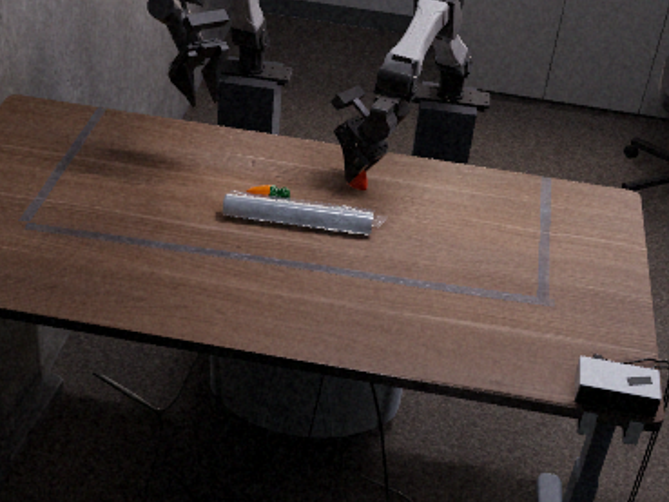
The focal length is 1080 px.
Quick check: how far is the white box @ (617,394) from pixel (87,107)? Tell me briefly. 4.5 ft or so.
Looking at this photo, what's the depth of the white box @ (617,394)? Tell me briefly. Looks like 6.0 ft.
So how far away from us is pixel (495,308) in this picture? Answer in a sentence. Its depth is about 6.7 ft.
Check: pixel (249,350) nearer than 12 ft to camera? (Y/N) Y
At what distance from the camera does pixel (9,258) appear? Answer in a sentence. The depth is 6.7 ft.
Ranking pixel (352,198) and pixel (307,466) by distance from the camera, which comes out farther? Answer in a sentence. Pixel (307,466) is the farther one.
